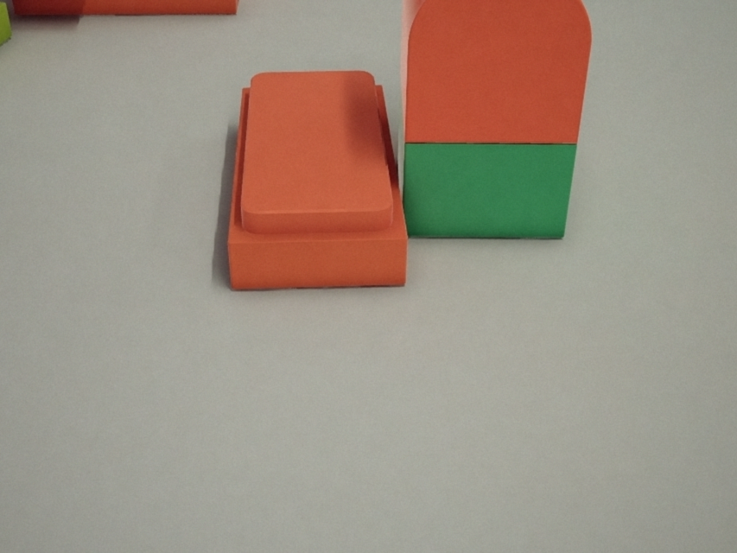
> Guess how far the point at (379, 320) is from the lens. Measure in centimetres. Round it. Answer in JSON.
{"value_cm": 18}
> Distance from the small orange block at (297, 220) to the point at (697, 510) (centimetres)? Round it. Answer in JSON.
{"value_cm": 8}
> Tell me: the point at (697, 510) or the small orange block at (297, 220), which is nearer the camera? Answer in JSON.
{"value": "point at (697, 510)"}
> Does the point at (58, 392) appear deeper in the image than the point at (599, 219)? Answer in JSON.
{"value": false}
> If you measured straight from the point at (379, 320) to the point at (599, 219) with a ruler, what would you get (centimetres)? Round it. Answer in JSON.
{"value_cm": 5}
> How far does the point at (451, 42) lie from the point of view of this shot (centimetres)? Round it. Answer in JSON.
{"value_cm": 17}
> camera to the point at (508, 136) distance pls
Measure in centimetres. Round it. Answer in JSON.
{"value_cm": 18}
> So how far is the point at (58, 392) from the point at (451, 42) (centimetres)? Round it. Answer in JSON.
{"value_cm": 9}
